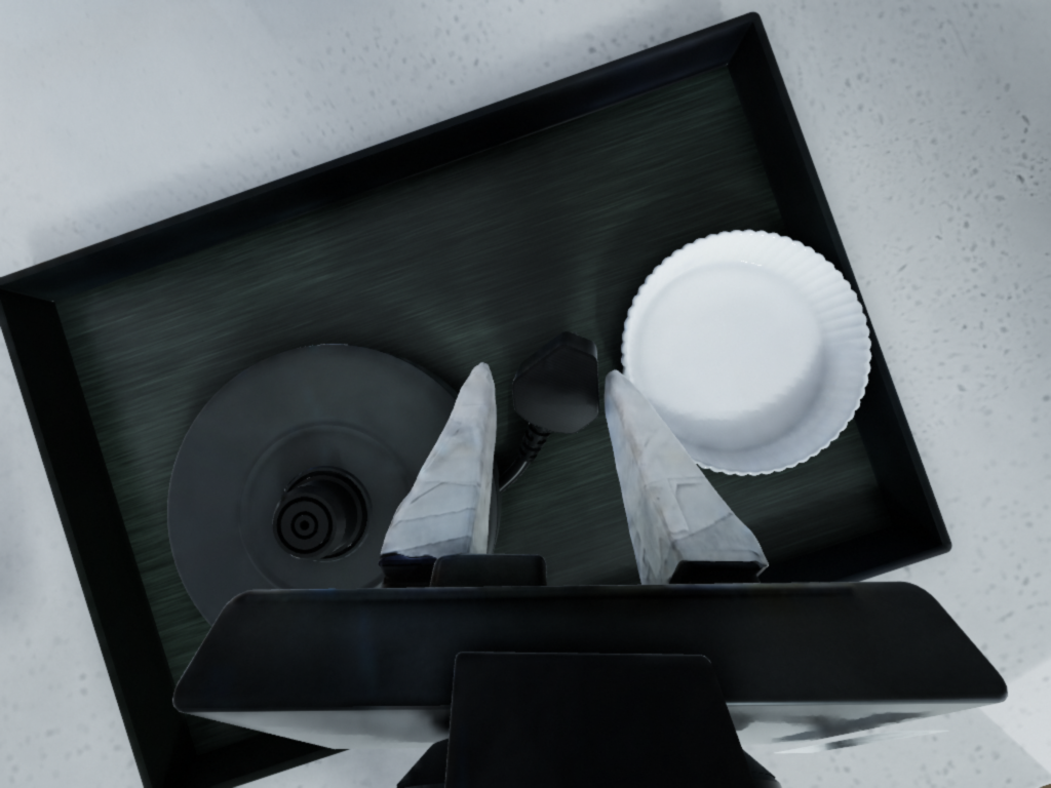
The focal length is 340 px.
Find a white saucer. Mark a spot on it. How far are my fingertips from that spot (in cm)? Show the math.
Where the fingertips would meet: pixel (549, 375), depth ~ 13.3 cm
White saucer: pixel (736, 315), depth ~ 15.2 cm
Ahead = object depth - fingertip depth = 15.2 - 13.3 = 1.9 cm
Right of the fingertips ~ 8.6 cm
Down from the fingertips ~ -2.9 cm
Distance = sqrt(ahead**2 + right**2 + down**2) = sqrt(1.9**2 + 8.6**2 + (-2.9)**2) = 9.3 cm
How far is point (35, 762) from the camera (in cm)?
16.3
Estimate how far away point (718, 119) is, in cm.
15.6
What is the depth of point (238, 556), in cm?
13.9
